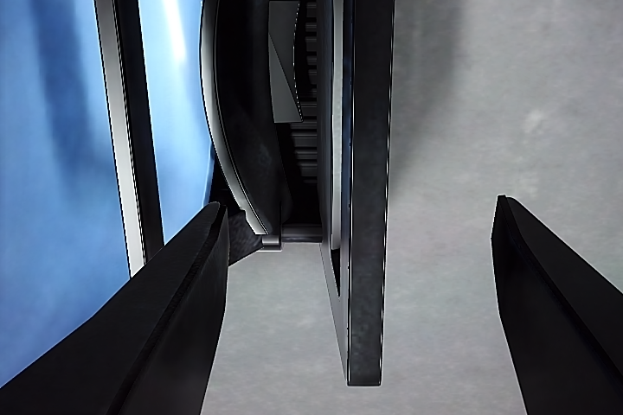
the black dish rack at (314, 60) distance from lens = 21.8 cm
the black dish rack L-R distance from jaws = left: 1.0 cm
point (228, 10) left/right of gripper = left
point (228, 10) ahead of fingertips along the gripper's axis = 7.5 cm
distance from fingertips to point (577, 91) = 11.8 cm
